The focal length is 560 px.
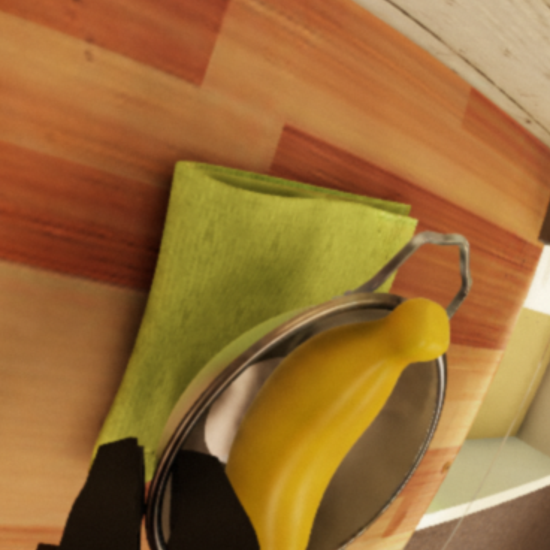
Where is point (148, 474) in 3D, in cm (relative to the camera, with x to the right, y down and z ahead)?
(-3.7, 6.3, 16.6)

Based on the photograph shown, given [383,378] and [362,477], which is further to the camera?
[362,477]

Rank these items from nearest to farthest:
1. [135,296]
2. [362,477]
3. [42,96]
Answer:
[42,96] < [135,296] < [362,477]

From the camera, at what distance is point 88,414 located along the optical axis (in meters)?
0.159

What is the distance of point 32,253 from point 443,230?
0.163m

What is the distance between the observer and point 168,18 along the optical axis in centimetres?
13.4

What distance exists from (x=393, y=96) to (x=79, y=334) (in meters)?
0.131

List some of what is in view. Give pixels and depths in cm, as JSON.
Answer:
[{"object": "yellow banana", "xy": [277, 477], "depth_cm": 14.2}]

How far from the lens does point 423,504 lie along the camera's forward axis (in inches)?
12.16

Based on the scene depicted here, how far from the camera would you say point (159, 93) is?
139 millimetres

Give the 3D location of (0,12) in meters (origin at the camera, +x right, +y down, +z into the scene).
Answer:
(-0.062, -0.061, 0.109)

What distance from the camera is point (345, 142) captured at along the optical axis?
7.18 inches

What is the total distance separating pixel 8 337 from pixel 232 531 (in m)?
0.078

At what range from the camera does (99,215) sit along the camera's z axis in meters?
0.141

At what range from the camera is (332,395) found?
13.2 cm

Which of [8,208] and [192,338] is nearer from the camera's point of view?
[8,208]

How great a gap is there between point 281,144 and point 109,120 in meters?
0.055

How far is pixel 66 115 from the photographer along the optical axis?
0.127m
